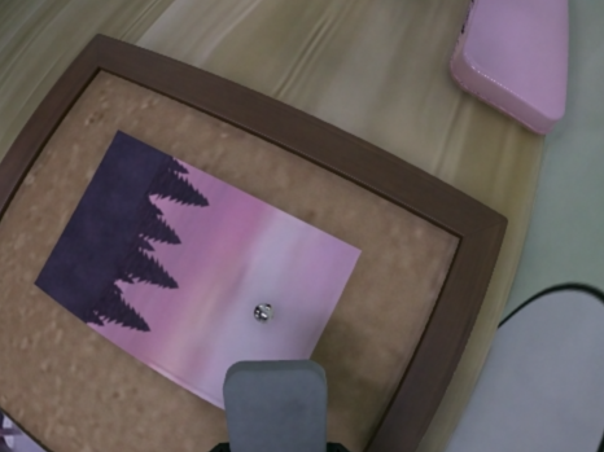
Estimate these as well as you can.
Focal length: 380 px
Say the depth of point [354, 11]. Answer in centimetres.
25.2 centimetres.
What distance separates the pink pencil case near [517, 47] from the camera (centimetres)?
22.6 centimetres.
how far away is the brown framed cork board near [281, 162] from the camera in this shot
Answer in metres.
0.199 metres.
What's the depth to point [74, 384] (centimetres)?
16.1 centimetres.
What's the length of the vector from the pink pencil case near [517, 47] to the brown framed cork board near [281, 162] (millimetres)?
199 millimetres.
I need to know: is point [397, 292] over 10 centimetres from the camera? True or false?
True.
